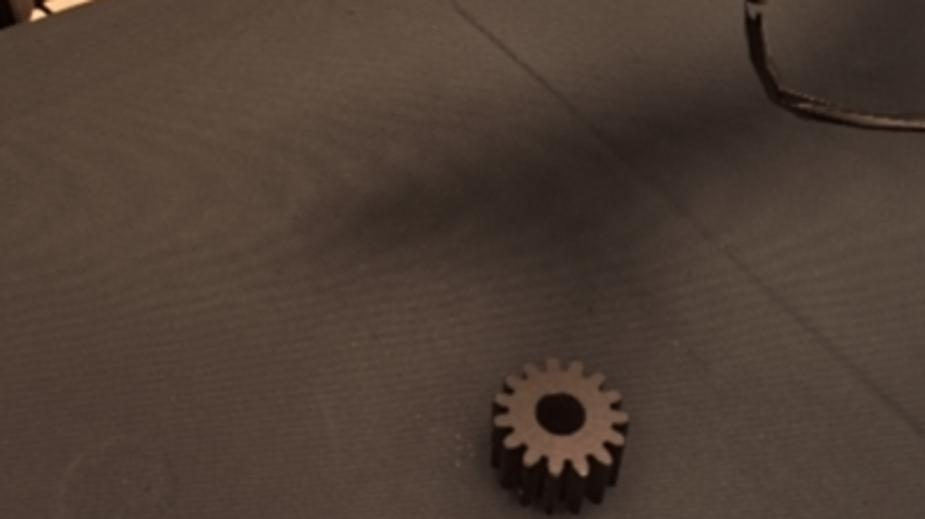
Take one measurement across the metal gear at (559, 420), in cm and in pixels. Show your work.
Physical size ~ 4.4 cm
Edge pixels: (544, 511), (568, 368)
Size in the image = sqrt((568 - 544)**2 + (511 - 368)**2) = 145 px
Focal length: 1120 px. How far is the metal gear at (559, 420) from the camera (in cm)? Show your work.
Distance = focal length * physical size / size in the image = 1120 * 4.4 / 145 = 34.0 cm
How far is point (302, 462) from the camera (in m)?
0.364
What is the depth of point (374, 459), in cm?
36.4
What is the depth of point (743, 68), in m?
0.495
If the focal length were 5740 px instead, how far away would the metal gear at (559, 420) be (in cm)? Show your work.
Distance = focal length * physical size / size in the image = 5740 * 4.4 / 145 = 174.2 cm
